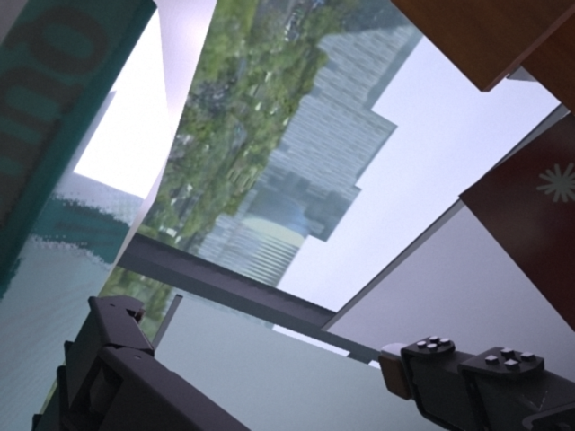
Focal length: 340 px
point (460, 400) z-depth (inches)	5
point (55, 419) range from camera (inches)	4
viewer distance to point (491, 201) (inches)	11
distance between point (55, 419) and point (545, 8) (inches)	8
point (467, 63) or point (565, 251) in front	point (467, 63)
